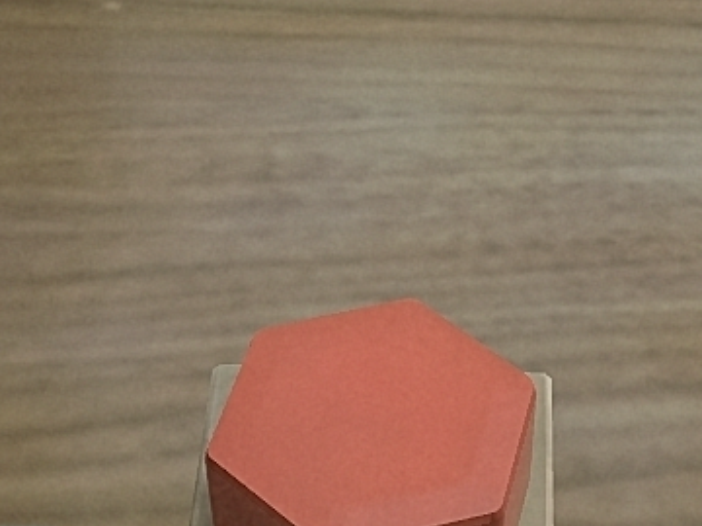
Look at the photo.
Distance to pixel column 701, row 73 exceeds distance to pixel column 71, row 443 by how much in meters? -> 0.045 metres
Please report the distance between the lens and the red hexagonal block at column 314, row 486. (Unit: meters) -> 0.136 metres
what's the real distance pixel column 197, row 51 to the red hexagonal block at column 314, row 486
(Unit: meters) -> 0.161 metres
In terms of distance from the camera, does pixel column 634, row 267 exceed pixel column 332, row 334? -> yes
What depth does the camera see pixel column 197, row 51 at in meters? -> 0.288 metres
